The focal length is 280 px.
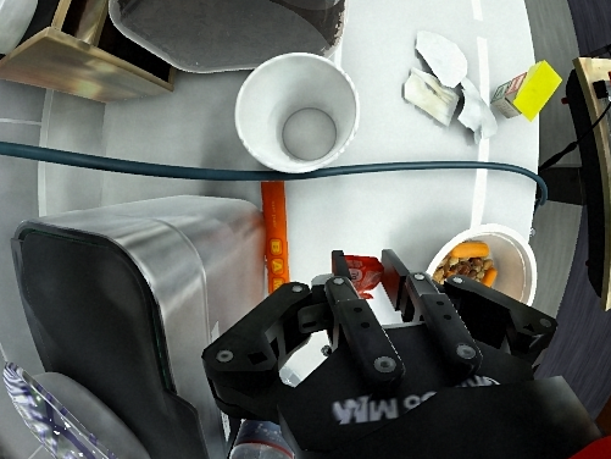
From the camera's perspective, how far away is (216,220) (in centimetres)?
20.0

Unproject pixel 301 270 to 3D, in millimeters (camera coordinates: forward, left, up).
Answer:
(321, 4, -47)

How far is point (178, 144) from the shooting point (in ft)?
1.011

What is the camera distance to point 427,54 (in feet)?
0.835

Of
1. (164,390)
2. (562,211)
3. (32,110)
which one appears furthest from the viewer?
(562,211)

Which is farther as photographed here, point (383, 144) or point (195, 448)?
point (383, 144)

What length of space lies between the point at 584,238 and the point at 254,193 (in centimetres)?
181.4

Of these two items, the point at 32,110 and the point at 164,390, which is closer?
the point at 164,390

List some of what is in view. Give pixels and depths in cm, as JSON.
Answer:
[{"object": "printed block", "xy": [506, 111], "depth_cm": 25.1}, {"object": "blue cable", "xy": [331, 171], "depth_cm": 24.7}, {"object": "long orange strip", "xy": [278, 248], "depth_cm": 31.3}, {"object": "paper cup", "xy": [311, 97], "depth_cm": 24.9}, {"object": "white crumpled napkin", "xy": [475, 115], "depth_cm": 24.5}]

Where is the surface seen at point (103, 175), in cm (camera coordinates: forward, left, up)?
(32.6, 29.1, 7.8)

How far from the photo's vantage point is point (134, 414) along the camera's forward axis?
0.118 m

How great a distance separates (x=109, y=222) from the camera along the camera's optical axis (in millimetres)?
125

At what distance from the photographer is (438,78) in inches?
10.41

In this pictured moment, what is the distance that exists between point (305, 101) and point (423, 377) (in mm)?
261

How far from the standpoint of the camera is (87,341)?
11.1cm

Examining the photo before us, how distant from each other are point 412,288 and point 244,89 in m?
0.169

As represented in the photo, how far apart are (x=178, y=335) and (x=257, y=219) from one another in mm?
178

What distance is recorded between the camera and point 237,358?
3.00 inches
